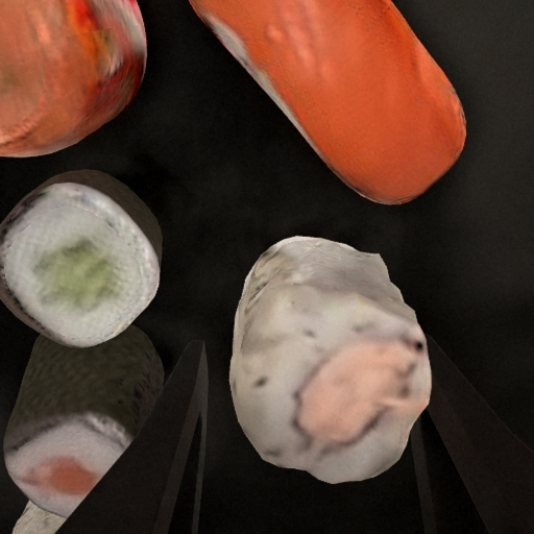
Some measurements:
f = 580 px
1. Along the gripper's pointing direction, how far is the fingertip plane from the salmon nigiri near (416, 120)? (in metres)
0.010
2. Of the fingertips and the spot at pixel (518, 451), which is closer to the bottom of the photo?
the spot at pixel (518, 451)
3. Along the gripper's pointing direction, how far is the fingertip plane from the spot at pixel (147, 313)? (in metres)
0.017
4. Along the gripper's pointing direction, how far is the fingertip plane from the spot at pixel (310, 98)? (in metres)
0.011
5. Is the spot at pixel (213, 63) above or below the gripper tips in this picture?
above
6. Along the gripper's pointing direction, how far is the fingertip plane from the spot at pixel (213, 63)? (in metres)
0.034
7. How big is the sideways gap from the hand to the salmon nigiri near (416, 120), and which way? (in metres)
0.017 to the right
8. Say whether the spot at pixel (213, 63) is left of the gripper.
yep
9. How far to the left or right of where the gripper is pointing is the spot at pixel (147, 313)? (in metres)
0.039 to the left
